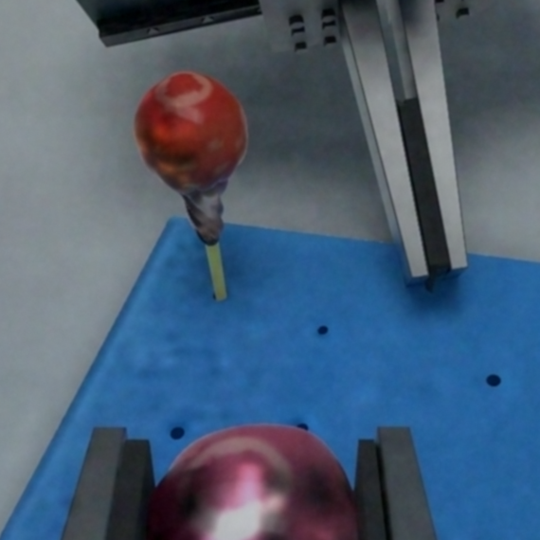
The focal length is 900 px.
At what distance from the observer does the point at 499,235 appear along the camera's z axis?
0.839 ft

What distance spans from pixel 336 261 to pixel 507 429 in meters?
0.066

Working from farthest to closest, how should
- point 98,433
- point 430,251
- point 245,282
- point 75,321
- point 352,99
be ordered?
point 352,99 > point 75,321 > point 245,282 > point 430,251 > point 98,433

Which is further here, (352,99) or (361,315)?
(352,99)

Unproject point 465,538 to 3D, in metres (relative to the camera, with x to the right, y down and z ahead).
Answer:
(0.041, 0.056, 0.184)

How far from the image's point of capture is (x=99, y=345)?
0.254 meters

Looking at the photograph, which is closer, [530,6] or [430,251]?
[430,251]

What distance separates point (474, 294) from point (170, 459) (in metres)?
0.085

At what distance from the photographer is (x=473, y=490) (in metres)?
0.191

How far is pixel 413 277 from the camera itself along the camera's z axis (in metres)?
0.208

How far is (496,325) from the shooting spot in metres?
0.218

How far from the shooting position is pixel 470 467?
195mm

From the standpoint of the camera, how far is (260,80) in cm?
32.1

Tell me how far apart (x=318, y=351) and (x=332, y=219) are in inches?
2.40

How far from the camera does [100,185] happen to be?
299 mm

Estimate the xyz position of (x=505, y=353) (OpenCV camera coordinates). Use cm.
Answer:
(5.6, 2.0, 21.2)

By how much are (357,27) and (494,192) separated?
0.253 ft
